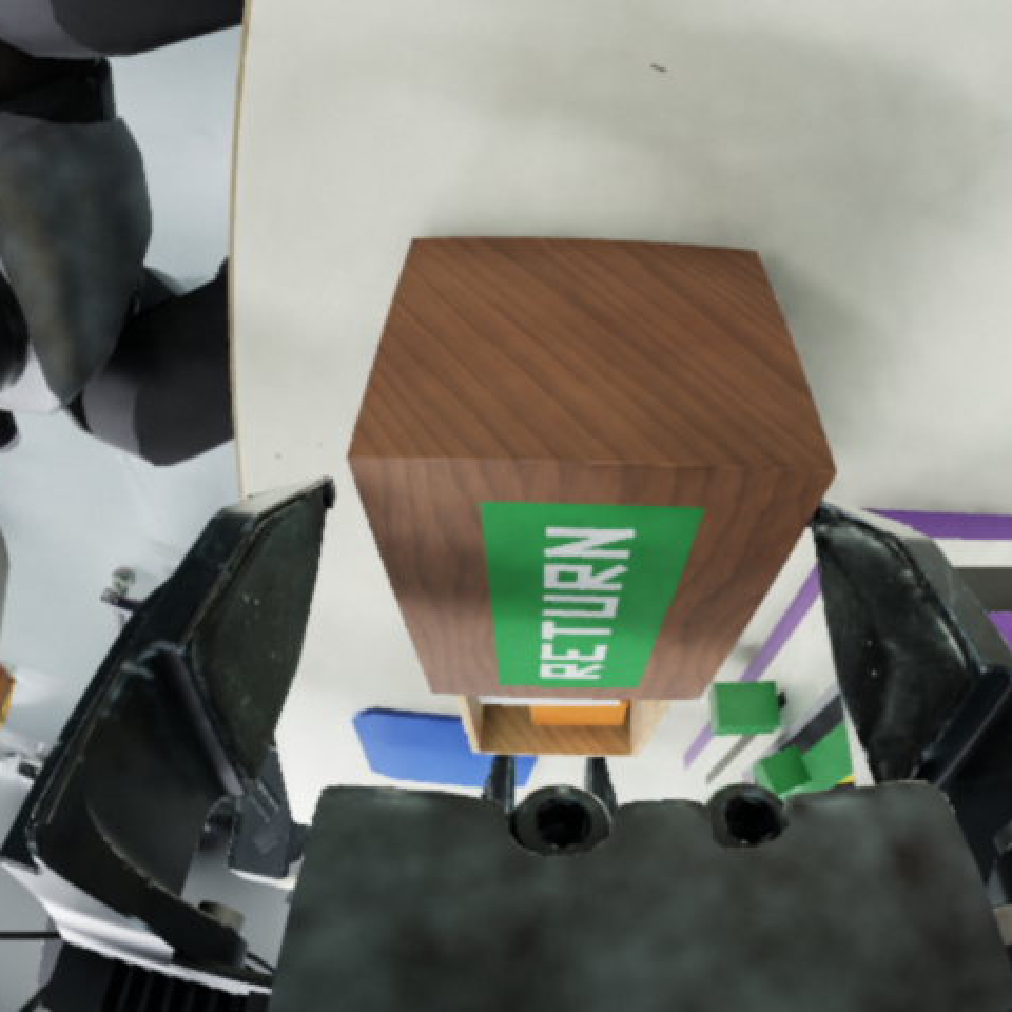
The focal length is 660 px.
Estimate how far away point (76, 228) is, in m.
0.192
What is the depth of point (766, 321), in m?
0.103
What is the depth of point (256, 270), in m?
0.129
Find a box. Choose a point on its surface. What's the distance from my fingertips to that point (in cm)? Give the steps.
Where the fingertips would meet: at (574, 501), depth: about 11.0 cm
Box: at (559, 439), depth: about 8.7 cm
Forward = object depth - fingertip depth = 8.7 - 11.0 = -2.3 cm
Right of the fingertips: about -0.4 cm
Down from the fingertips: about -0.8 cm
Straight-line distance = sqrt(forward^2 + right^2 + down^2) = sqrt((-2.3)^2 + (-0.4)^2 + (-0.8)^2) = 2.5 cm
